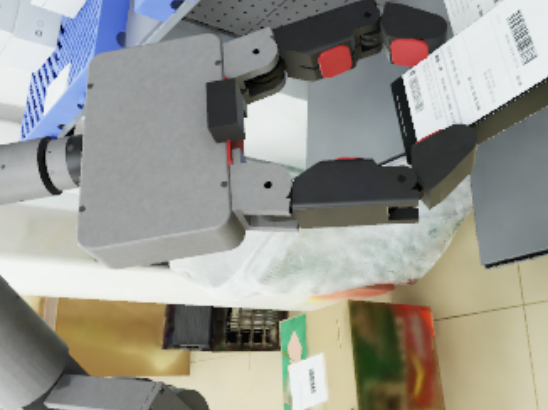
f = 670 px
Estimate the true distance between the spot at [138, 94] and the spot at [466, 378]. -> 1.33 m
Could you estimate how much farther the cardboard carton at [362, 357] is from the camera than the spot at [333, 135]? -> 0.39 m
How far back from the lens is the spot at [513, 118]? -> 0.47 m
What's the depth to the spot at [135, 257]? -> 0.51 m
